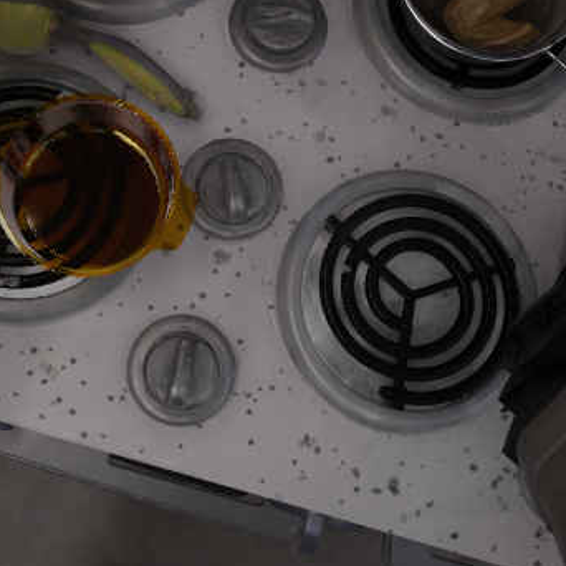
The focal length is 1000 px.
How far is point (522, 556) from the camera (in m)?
0.49
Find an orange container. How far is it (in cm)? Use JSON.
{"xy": [60, 171], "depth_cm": 49.7}
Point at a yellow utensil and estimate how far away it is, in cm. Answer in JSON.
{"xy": [9, 28], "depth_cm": 53.3}
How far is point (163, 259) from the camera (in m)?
0.51
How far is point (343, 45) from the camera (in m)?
0.55
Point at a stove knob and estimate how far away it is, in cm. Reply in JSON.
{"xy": [239, 181], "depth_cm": 50.1}
